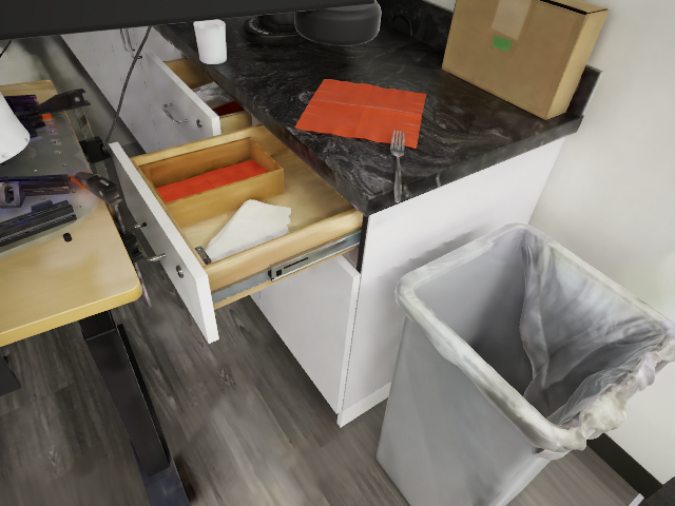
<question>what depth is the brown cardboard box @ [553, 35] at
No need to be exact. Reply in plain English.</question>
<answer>From the lens, the brown cardboard box @ [553, 35] is about 0.94 m away.</answer>
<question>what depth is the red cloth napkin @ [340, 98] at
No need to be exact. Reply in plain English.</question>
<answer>From the lens, the red cloth napkin @ [340, 98] is about 1.04 m away.</answer>
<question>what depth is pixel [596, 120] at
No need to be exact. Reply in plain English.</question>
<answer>From the lens, pixel [596, 120] is about 1.03 m away.</answer>
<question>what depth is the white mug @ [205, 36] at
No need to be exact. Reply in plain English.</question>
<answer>From the lens, the white mug @ [205, 36] is about 1.08 m away.</answer>
